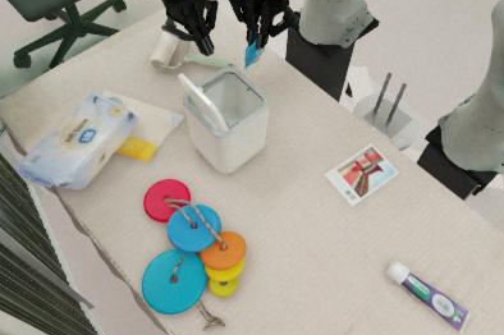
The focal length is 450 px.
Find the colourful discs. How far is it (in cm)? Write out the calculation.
Location: (157, 283)
Endpoints: (149, 305), (205, 284)
Size in pixels = √((205 - 149)² + (305 - 284)²) = 60 px
Actual size ≈ 10.3 cm
Depth = focal length × actual size / size in pixels = 450 × 10.3 / 60 = 77.2 cm
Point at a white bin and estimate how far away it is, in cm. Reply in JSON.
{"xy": [227, 138], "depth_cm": 86.0}
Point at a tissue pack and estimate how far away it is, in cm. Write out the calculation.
Location: (79, 155)
Endpoints: (41, 185), (123, 103)
Size in pixels = √((123 - 41)² + (185 - 103)²) = 116 px
Actual size ≈ 22.7 cm
Depth = focal length × actual size / size in pixels = 450 × 22.7 / 116 = 88.1 cm
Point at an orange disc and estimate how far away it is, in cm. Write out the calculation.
Location: (215, 261)
Endpoints: (208, 268), (242, 236)
Size in pixels = √((242 - 208)² + (268 - 236)²) = 47 px
Actual size ≈ 8.7 cm
Depth = focal length × actual size / size in pixels = 450 × 8.7 / 47 = 83.3 cm
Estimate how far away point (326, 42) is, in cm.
121.7
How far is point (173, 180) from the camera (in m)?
0.956
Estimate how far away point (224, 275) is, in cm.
82.7
